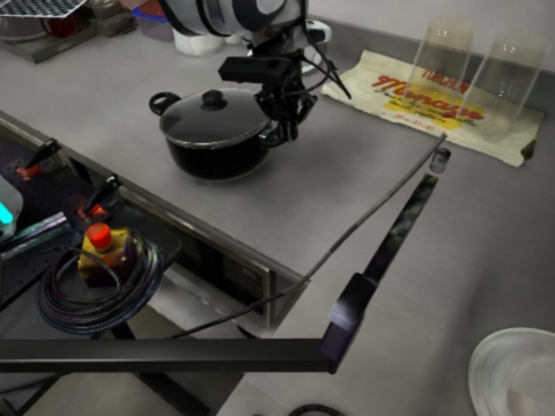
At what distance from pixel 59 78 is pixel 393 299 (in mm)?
1149

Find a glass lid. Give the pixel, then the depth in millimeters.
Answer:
(184, 124), 808 millimeters

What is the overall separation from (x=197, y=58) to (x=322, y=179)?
672 mm

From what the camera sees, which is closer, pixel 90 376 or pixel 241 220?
pixel 241 220

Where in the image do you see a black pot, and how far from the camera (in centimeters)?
[215, 165], 81.4 centimeters

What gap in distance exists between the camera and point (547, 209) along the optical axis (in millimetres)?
853

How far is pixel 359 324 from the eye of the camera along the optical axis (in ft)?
1.14

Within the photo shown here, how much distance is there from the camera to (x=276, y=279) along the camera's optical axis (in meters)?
0.99

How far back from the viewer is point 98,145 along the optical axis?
3.196 feet

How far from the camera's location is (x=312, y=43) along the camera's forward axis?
0.62 metres

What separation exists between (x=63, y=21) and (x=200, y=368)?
1426mm

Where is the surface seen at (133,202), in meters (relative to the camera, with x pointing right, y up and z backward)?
(-0.397, 0.014, -1.075)

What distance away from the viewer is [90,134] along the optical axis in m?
1.00

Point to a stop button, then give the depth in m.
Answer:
(116, 244), 0.643 m

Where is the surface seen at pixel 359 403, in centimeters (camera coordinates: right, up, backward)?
(11.6, -28.1, -58.5)

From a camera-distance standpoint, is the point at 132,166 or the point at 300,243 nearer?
the point at 300,243

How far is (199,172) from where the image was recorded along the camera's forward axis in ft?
2.74

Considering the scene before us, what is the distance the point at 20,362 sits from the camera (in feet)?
1.10

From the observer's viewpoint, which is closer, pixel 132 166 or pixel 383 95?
pixel 132 166

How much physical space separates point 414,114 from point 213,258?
0.64m

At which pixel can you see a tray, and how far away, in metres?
(84, 32), 1.347 metres
